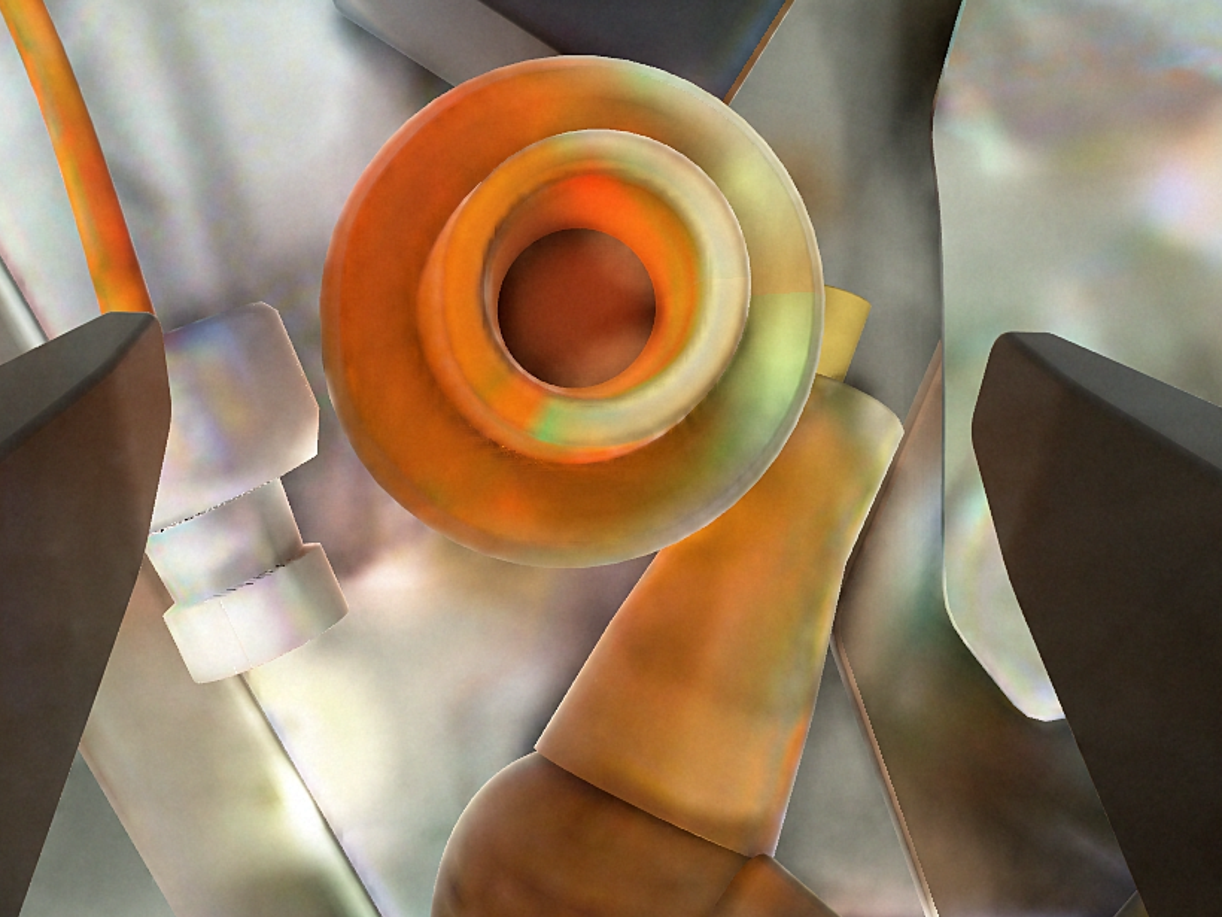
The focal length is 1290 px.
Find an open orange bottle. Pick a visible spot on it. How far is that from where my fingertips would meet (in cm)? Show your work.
Where the fingertips would meet: pixel (573, 381), depth: about 11.1 cm
Open orange bottle: pixel (544, 377), depth: about 9.9 cm
Ahead = object depth - fingertip depth = 9.9 - 11.1 = -1.2 cm
Right of the fingertips: about -0.3 cm
Down from the fingertips: about 0.1 cm
Straight-line distance = sqrt(ahead^2 + right^2 + down^2) = sqrt((-1.2)^2 + (-0.3)^2 + 0.1^2) = 1.2 cm
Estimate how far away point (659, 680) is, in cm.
15.7
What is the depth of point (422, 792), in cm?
18.8
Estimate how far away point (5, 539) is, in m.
0.08
